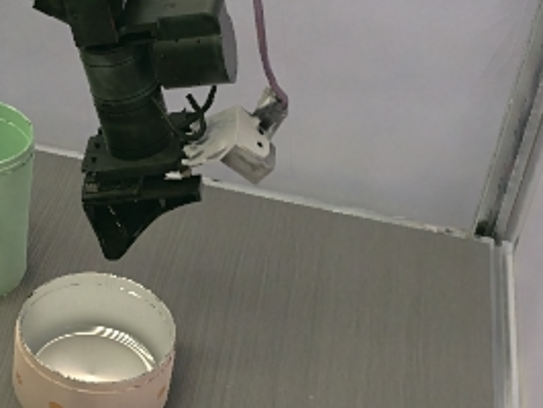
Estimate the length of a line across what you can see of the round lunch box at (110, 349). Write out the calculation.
Actual size ≈ 13.4 cm
Edge pixels: (14, 349), (175, 349)
Size in pixels = 175 − 14 = 161 px
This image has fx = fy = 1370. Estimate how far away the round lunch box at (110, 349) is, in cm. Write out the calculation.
Distance from the camera = focal length × actual size / size in pixels = 1370 × 13.4 / 161 = 114.0 cm
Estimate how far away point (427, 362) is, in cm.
125.5
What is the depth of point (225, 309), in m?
1.292
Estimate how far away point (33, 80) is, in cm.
152.0
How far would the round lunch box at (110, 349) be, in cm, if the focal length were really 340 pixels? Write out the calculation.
Distance from the camera = focal length × actual size / size in pixels = 340 × 13.4 / 161 = 28.3 cm
